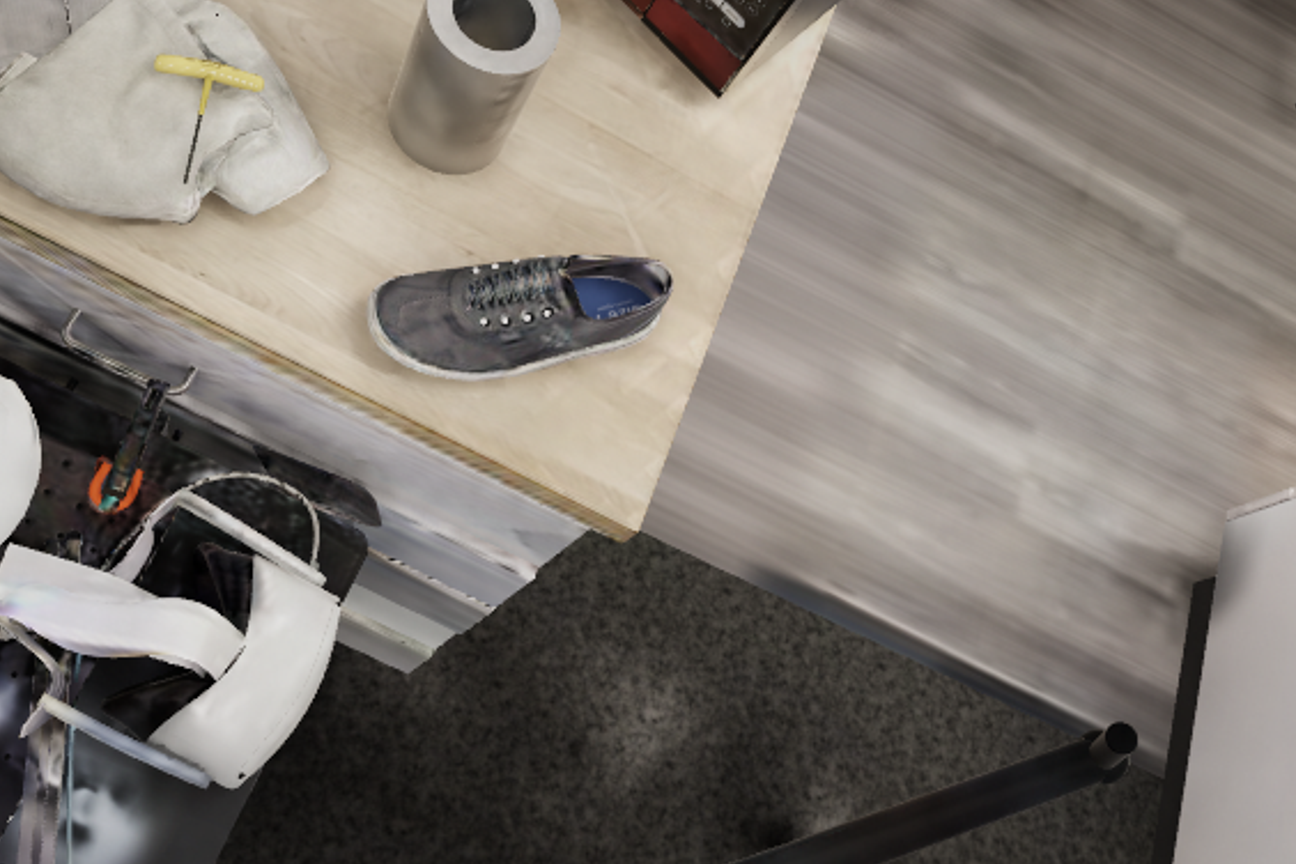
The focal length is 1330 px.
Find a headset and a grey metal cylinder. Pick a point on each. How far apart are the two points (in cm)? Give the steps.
Headset: at (180, 713), depth ~ 89.3 cm
Grey metal cylinder: at (460, 113), depth ~ 99.6 cm
Difference across the image ~ 45.7 cm
Depth difference = 99.6 - 89.3 = 10.3 cm
Distance = sqrt(difference across the image**2 + depth difference**2) = sqrt(45.7**2 + 10.3**2) = 46.8 cm
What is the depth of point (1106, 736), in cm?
75.9
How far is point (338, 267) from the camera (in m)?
1.02
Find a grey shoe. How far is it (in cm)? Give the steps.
Position in the image: (623, 295)
Opposite edges: (372, 337), (668, 296)
Size in pixels = sqrt((668 - 372)**2 + (337 - 296)**2) = 299 px
Real size ~ 24.3 cm
Depth = focal length * real size / size in pixels = 1330 * 24.3 / 299 = 108.1 cm
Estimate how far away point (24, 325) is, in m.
1.12
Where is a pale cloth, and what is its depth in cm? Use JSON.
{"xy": [88, 109], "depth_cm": 94.8}
